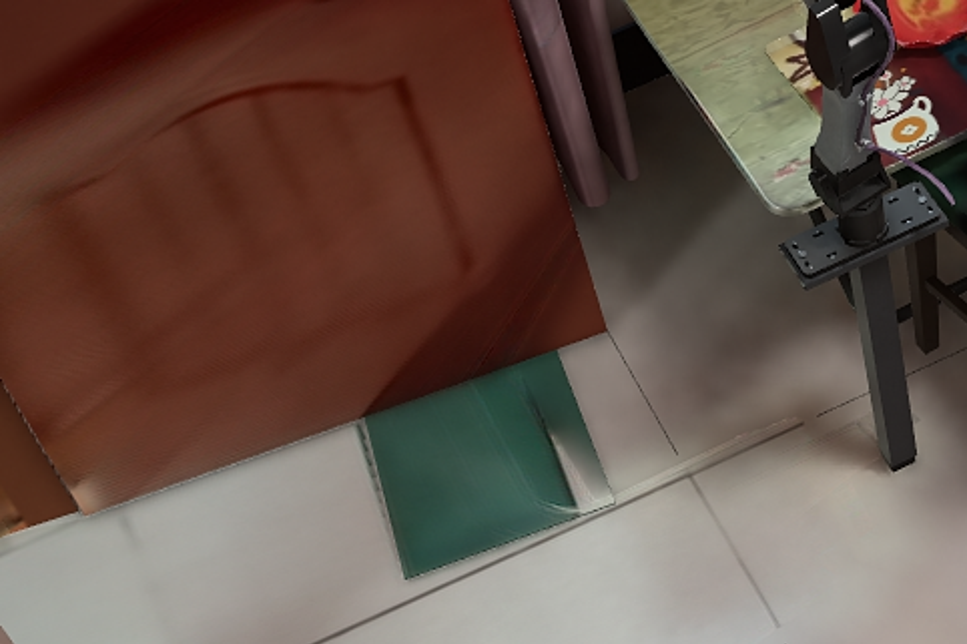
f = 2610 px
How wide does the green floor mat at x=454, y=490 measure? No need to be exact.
roughly 0.3 m
